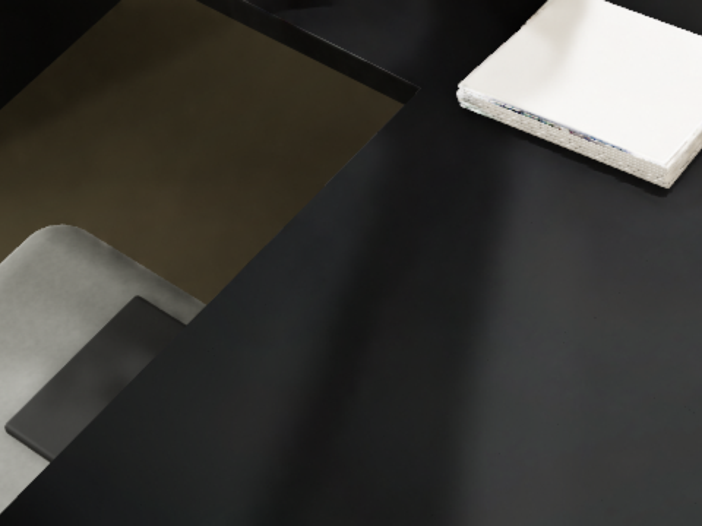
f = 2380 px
Pixel [595, 199] lies at roughly 4.3 feet from the camera.
The direct distance between pixel [416, 351] and pixel [595, 199] works out to 0.4 feet.
Of pixel [416, 351] and pixel [127, 56], the more remote from the camera is pixel [127, 56].
Comparing how far pixel [263, 154] and pixel [647, 203] are from the camera, the nearer is pixel [647, 203].
